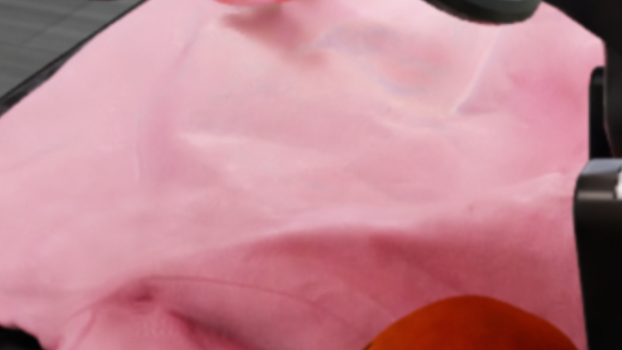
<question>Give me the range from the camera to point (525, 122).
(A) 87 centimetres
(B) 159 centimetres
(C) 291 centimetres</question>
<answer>A</answer>
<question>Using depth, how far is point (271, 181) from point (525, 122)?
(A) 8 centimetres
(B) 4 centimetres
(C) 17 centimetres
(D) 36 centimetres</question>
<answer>A</answer>
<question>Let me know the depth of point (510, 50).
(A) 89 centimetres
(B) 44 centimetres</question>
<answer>A</answer>
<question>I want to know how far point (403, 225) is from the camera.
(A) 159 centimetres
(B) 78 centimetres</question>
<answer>B</answer>
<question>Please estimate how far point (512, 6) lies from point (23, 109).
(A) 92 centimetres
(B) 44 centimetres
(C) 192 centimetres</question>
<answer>B</answer>
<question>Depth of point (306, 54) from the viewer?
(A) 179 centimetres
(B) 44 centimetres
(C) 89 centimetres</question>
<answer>C</answer>
